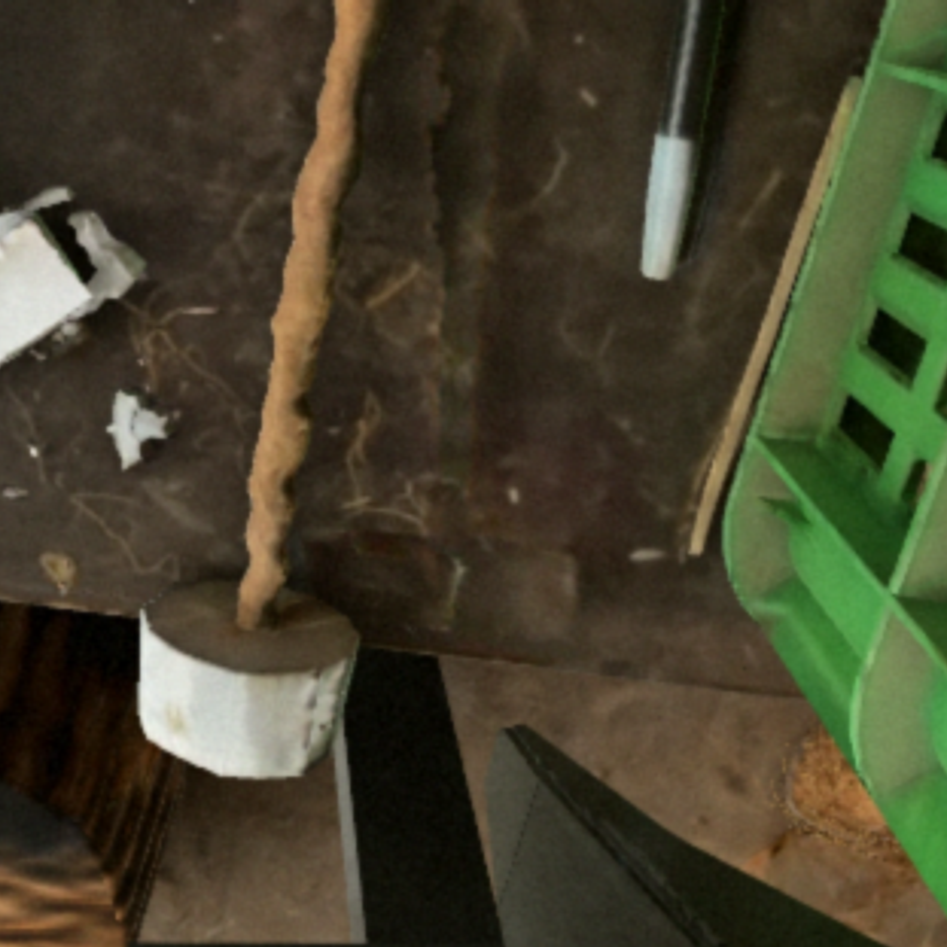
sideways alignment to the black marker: Right: 0.11 m.
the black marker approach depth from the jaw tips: 0.24 m.
